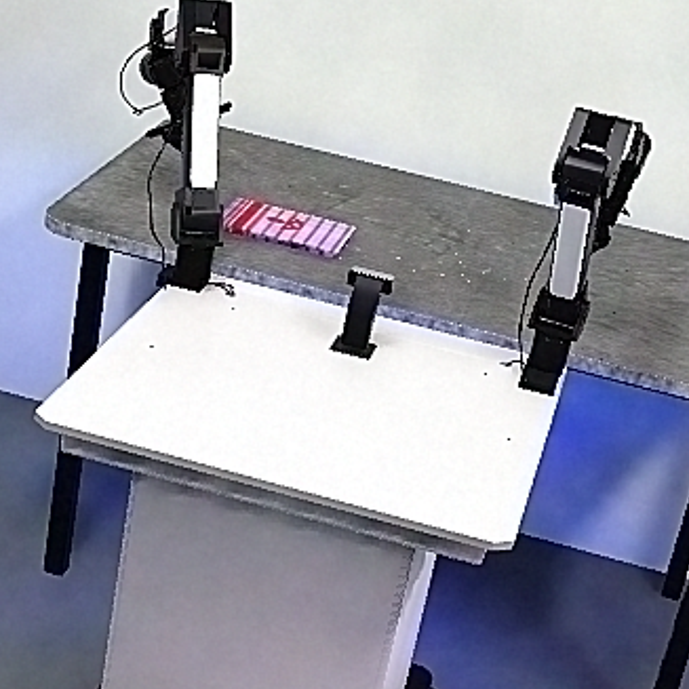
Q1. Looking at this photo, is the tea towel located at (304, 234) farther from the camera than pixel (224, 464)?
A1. yep

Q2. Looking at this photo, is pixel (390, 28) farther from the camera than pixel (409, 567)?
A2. yep

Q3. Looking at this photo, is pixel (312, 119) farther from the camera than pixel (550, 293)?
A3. yep

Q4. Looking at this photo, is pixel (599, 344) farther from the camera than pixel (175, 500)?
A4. yep

